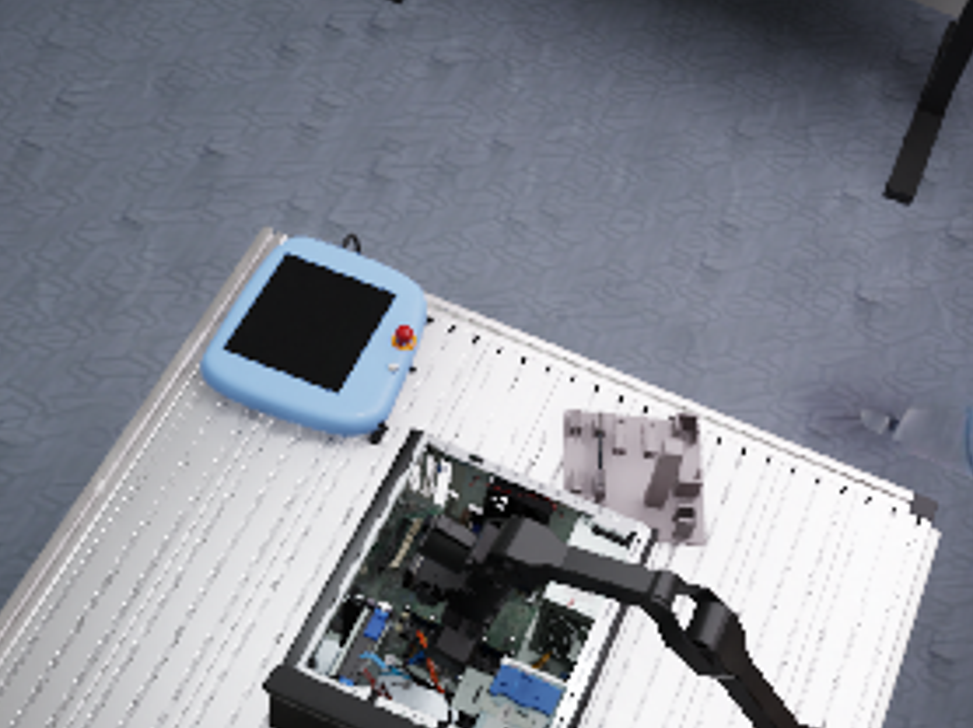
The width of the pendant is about 28cm.
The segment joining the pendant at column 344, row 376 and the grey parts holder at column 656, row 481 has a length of 48cm.
